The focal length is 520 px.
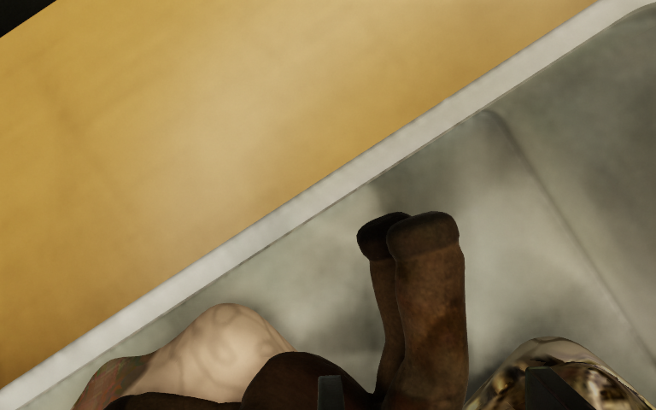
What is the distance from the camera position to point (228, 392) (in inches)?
9.47

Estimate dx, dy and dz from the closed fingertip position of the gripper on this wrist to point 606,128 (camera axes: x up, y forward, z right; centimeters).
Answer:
(8.7, 2.9, 7.0)

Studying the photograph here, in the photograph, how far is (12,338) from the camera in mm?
295

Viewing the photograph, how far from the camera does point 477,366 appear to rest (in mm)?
287

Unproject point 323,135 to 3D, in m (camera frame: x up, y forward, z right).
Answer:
(0.038, 0.283, -0.003)

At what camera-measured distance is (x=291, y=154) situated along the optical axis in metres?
0.28

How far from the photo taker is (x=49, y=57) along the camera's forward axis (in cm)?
28.3

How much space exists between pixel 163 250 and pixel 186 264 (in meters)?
0.01

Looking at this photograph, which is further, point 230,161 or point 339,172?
point 230,161

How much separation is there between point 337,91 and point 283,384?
0.15 metres

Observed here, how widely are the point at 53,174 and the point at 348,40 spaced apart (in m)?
0.18

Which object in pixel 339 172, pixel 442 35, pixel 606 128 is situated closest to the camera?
pixel 339 172

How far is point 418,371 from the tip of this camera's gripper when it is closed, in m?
0.03

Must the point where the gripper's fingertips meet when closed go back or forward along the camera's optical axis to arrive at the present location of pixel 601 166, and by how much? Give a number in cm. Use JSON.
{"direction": "forward", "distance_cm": 4.9}

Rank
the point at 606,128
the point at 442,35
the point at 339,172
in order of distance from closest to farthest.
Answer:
the point at 339,172 < the point at 606,128 < the point at 442,35

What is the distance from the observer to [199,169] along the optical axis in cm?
28.5

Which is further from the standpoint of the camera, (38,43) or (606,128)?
(38,43)

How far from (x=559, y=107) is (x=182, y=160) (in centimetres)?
19.0

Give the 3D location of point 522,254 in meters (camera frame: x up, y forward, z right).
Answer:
(-0.027, 0.282, 0.106)

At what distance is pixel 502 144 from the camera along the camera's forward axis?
0.912 ft

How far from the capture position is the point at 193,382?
246 millimetres

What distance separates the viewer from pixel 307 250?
0.933ft

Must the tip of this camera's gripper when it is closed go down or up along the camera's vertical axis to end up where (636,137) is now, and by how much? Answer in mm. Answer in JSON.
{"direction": "up", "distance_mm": 82}

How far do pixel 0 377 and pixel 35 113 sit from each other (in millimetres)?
152

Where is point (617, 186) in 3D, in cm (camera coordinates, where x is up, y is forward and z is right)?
(0.7, 20.8, 11.6)

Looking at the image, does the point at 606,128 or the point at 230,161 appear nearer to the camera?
the point at 606,128

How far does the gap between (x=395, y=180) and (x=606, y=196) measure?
0.10 metres
